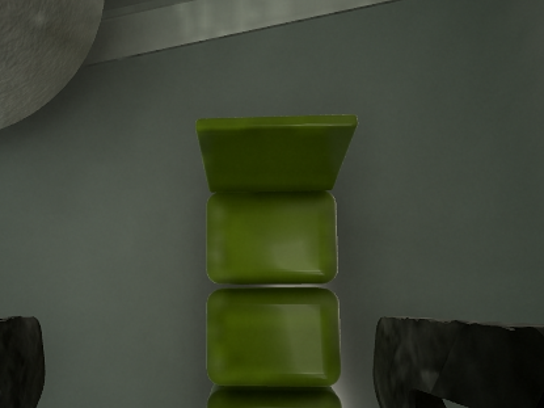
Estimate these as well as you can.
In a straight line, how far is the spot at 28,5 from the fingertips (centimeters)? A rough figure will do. 9 cm
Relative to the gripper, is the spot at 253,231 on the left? no
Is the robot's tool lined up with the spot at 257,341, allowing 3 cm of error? yes
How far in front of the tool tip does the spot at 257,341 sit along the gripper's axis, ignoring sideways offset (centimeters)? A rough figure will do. 1 cm
